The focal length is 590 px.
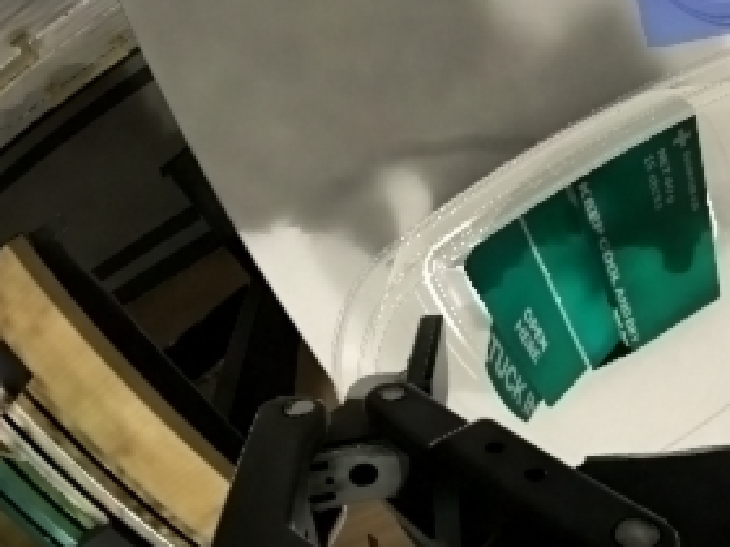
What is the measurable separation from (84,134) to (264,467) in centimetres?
114.5

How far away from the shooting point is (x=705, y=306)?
189 mm

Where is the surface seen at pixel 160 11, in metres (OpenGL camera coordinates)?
(-0.067, 0.079, -0.165)

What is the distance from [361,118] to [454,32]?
0.128 ft

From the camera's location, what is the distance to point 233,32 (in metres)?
0.17

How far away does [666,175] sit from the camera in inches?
5.70

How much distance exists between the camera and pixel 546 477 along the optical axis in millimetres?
78

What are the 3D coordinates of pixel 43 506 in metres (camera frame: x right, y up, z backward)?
(-0.285, -0.192, -0.432)

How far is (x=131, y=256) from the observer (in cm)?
114.6

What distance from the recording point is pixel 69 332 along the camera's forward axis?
1.347ft

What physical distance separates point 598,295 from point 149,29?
0.549 ft

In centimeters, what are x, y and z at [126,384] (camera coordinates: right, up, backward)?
(-18.7, -8.3, -42.9)

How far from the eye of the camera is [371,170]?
0.18m

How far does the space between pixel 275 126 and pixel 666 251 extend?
0.418 ft

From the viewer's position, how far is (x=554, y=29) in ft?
0.55

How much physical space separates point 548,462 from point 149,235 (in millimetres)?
1151

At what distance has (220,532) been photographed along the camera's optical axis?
0.08 meters
